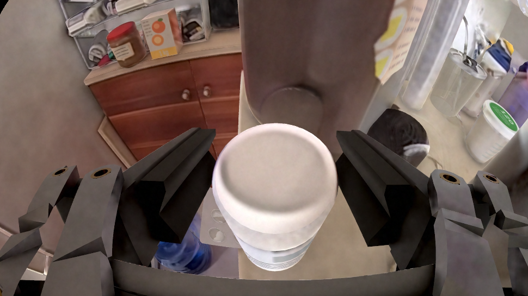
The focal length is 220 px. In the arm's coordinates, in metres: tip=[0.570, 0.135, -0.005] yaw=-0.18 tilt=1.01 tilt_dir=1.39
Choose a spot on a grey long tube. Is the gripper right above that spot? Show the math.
Grey long tube: at (455, 4)
Going straight down, the gripper lands at: (275, 162)
Error right in the image ≈ 0.254 m
Error up in the image ≈ 0.231 m
Image right, in the arm's axes = (cos(yaw), sin(yaw)) = (cos(-0.18), sin(-0.18)) = (0.984, -0.179)
Image up, in the arm's axes = (-sin(yaw), cos(yaw)) = (0.179, 0.984)
Move = error right × image right + error up × image up = 0.254 × (0.984, -0.179) + 0.231 × (0.179, 0.984) = (0.291, 0.182) m
New position = tip + move = (0.570, 0.135) + (0.291, 0.182) = (0.861, 0.317) m
Distance to move = √(0.291² + 0.182²) = 0.343 m
Lined up (within 0.02 m)? 0.343 ≥ 0.02, so no
